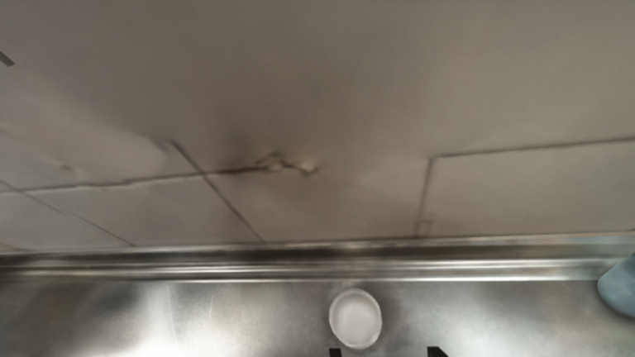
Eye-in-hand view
**Question:** Measure how much further back pixel (333, 271) is relative to the white cap at (363, 323). [millimetres]
**Answer:** 58 millimeters

**Question:** How much is the distance from pixel (355, 314) to the white cap at (363, 323) in millimetres?
**Answer:** 12 millimeters

**Question:** From the camera, how far is pixel (235, 340) in millimetres?
**Answer:** 311 millimeters

**Question:** Give me the range from the camera to pixel (623, 235). [millimetres]
**Answer:** 247 millimeters

